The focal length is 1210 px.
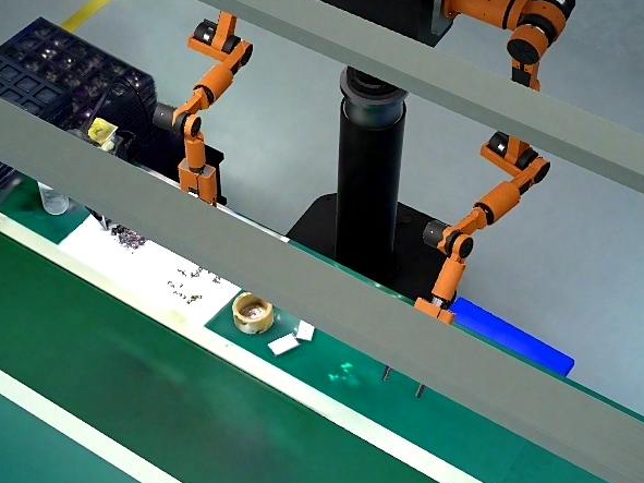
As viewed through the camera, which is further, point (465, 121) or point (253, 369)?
point (465, 121)

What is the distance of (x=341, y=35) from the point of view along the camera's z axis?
1930 millimetres

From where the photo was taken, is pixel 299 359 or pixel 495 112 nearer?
pixel 495 112

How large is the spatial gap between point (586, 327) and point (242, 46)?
1465mm

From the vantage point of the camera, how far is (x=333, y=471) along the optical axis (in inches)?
100.90

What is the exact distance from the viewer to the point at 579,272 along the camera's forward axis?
12.562 ft

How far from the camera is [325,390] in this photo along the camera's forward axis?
2693 millimetres

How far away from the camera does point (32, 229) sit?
9.789 ft

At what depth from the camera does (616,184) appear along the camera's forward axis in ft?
13.38

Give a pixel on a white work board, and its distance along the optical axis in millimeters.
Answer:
[138, 270], 2902 millimeters

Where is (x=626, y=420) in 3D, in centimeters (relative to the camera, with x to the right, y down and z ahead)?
(37.0, 21.7, 147.3)

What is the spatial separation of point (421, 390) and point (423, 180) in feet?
5.42

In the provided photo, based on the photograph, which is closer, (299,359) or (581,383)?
(299,359)

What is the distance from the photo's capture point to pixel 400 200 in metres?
4.01

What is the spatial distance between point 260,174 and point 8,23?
1251 millimetres

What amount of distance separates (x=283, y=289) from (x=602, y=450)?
45.3cm

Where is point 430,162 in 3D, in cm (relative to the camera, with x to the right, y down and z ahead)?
(37.2, -26.8, 412.9)

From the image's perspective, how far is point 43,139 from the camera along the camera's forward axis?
176.8cm
